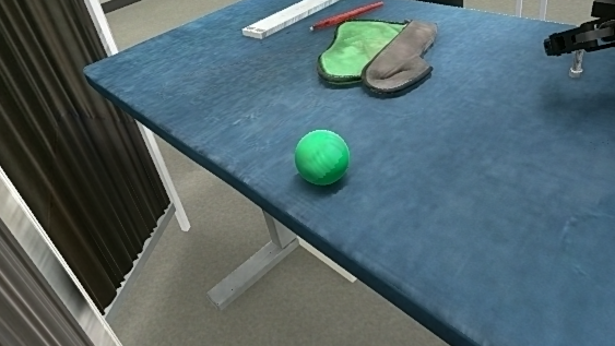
What is the distance between the camera and the point at <311, 165>? (Unit: inches)
19.7 in
What depth does the camera see the long white slab at <297, 11> at? (Unit: inches)
38.2 in
What is the distance between the camera and the green ball at <331, 153>? (Unit: inches)
19.6 in
Tell me if the point at <285, 231> is beyond 90 in from the camera. Return a boolean.
false
Distance from camera: which is greater, the point at <394, 23> or the point at <131, 271>?
the point at <131, 271>
Say the depth of the point at <352, 46>. (Unit: inches)
30.3 in
Can you tell how far the point at <312, 133> is from the camera? (Unit: inches)
20.2 in
